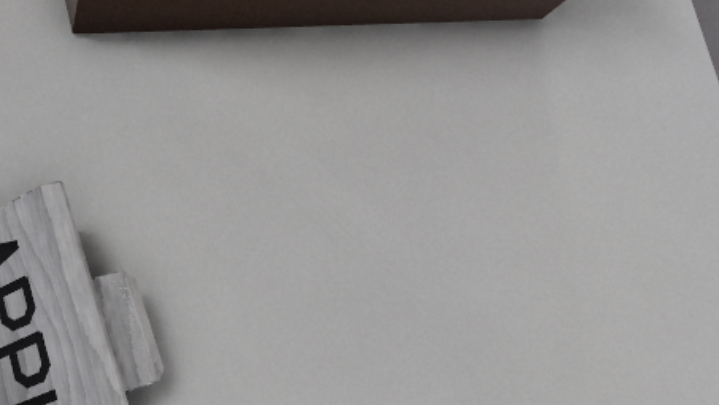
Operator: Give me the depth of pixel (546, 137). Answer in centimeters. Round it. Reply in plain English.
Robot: About 24 centimetres from the camera.
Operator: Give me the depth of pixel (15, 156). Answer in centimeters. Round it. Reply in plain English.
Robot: About 13 centimetres from the camera.
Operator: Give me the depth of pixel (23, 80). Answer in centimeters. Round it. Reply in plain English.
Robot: About 14 centimetres from the camera.
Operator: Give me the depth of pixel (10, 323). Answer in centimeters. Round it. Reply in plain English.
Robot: About 10 centimetres from the camera.
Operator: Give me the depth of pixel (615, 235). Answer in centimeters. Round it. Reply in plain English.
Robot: About 24 centimetres from the camera.
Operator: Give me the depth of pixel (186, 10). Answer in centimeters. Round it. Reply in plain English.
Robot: About 16 centimetres from the camera.
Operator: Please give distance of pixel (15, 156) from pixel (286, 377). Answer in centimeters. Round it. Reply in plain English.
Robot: 9 centimetres
